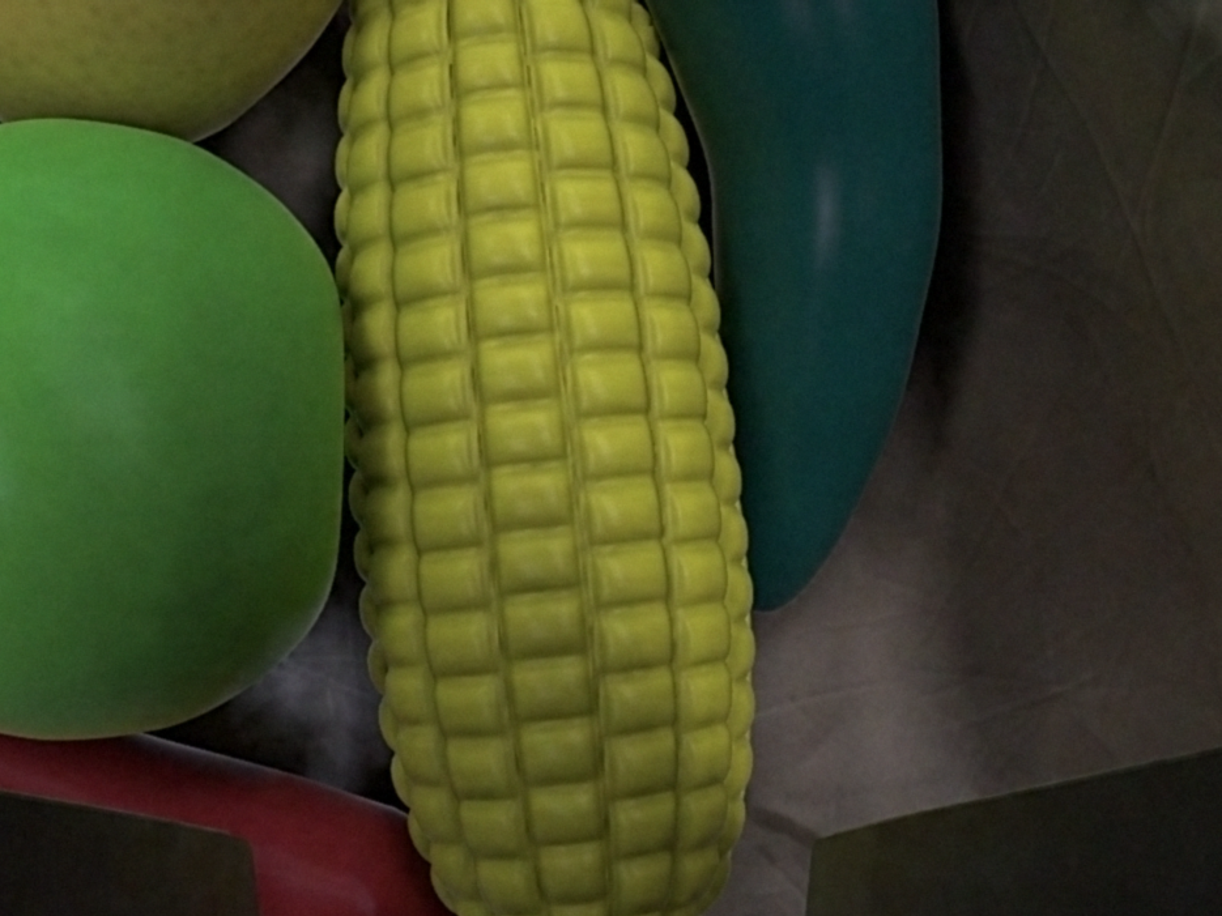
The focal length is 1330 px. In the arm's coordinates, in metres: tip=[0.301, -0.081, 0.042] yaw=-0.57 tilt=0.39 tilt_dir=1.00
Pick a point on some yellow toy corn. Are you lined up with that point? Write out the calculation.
Yellow toy corn: at (506, 686)
Spot straight below the gripper: (534, 877)
Gap right in the image ~ -0.003 m
Gap up in the image ~ 0.014 m
Image right, in the arm's axes = (cos(yaw), sin(yaw)) = (cos(-0.57), sin(-0.57)) = (0.842, -0.540)
Image up, in the arm's axes = (-sin(yaw), cos(yaw)) = (0.540, 0.842)
Move = gap right * image right + gap up * image up = -0.003 * (0.842, -0.540) + 0.014 * (0.540, 0.842) = (0.005, 0.013) m
Target = tip + move = (0.301, -0.081) + (0.005, 0.013) = (0.306, -0.068) m
Length of the move = sqrt(0.005**2 + 0.013**2) = 0.014 m
Lined up (within 0.02 m)? 0.014 < 0.02, so yes
